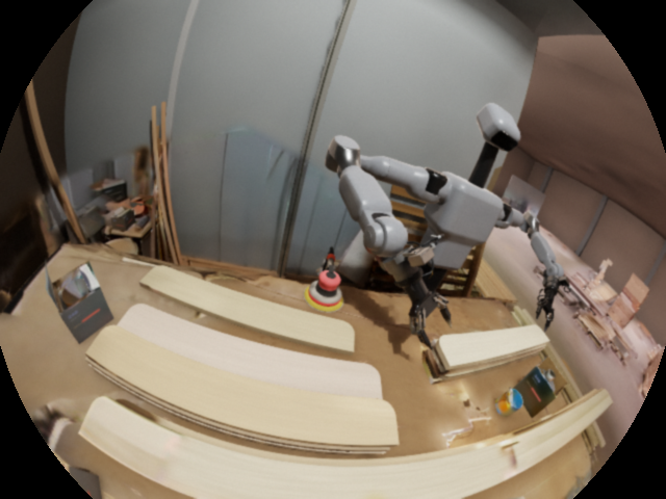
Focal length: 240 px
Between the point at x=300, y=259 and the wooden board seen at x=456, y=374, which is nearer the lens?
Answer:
the wooden board seen at x=456, y=374
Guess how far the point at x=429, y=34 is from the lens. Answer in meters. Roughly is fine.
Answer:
1.00 m
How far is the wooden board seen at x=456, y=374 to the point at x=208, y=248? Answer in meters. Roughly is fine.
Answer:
1.82 m
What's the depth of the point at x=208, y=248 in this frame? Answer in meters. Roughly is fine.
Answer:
1.73 m
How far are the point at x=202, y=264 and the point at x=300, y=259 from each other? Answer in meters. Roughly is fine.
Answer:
0.80 m
